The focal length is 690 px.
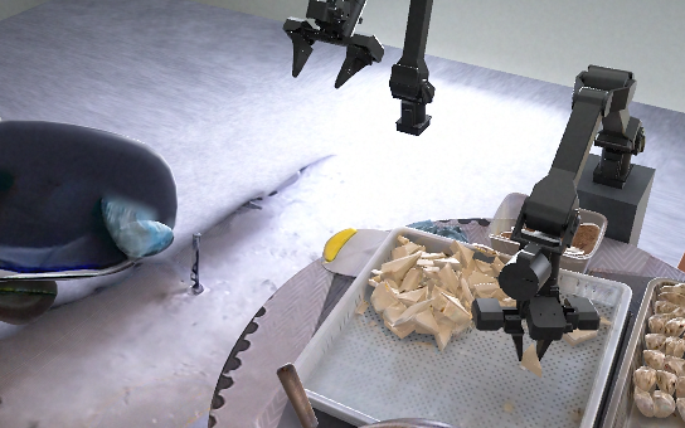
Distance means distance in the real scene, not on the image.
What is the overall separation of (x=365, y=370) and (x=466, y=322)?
0.656ft

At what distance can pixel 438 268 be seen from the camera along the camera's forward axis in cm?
130.3

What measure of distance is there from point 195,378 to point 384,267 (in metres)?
0.978

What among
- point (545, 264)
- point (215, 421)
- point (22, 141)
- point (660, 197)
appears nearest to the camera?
point (545, 264)

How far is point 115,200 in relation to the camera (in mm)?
2036

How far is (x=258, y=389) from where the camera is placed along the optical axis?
118.8 centimetres

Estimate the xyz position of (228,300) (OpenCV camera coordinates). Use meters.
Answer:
(-0.382, 0.289, 2.327)

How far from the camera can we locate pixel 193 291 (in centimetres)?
236.7

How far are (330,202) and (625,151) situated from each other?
1494 mm

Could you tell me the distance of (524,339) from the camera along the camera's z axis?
4.009 ft

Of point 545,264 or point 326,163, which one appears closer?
point 545,264

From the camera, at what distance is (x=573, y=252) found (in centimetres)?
134.0

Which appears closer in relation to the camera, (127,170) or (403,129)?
(403,129)

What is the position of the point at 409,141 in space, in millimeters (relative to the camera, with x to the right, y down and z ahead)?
(293, -315, 3017)

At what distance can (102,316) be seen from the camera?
231.2 centimetres

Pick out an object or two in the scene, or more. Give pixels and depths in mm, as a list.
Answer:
- ladle (299, 395): 950 mm

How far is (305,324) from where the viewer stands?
1.300m

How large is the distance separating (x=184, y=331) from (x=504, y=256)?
1.248 metres
